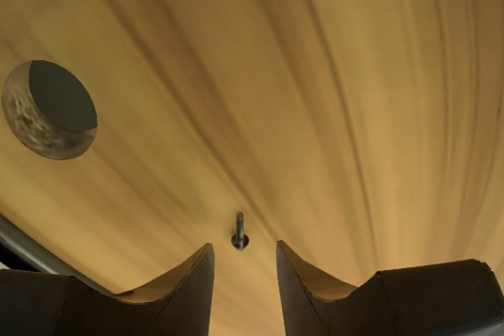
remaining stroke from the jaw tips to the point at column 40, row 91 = 16 cm
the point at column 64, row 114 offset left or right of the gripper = Left by 19 cm
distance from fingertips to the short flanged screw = 2 cm
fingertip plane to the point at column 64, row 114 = 17 cm
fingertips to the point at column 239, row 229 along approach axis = 1 cm
